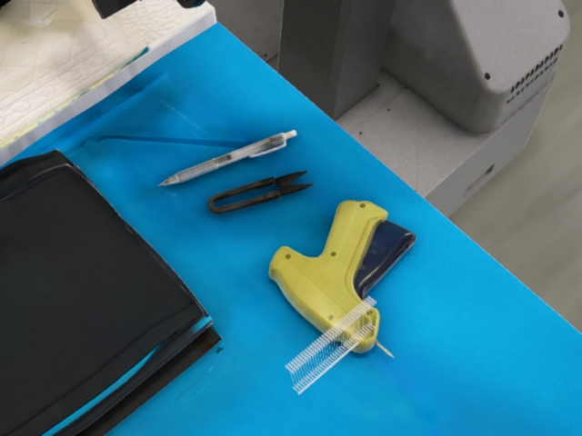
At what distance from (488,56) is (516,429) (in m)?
0.81

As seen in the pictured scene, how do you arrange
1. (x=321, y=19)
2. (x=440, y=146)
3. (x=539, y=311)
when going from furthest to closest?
(x=440, y=146) → (x=321, y=19) → (x=539, y=311)

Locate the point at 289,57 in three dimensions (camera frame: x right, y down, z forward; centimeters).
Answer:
(-0.2, -24.3, 165.5)

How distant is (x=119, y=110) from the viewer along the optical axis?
1.08 meters

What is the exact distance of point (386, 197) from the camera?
1.05 m

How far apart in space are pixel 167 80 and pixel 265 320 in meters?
0.28

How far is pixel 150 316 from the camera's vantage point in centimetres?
93.2

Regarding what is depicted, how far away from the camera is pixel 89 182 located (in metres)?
1.02

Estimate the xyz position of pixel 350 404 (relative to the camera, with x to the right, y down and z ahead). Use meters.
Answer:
(0.051, 0.161, 0.940)

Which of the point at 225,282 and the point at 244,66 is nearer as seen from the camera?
the point at 225,282

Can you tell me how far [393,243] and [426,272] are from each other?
4.1 cm

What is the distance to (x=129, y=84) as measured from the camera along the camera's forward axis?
1100 mm

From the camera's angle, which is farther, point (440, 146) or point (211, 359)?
point (440, 146)

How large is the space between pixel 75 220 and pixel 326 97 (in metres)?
0.74

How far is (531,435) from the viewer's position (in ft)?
3.07

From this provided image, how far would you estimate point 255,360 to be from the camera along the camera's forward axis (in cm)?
95.5

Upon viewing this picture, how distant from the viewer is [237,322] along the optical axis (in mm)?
973
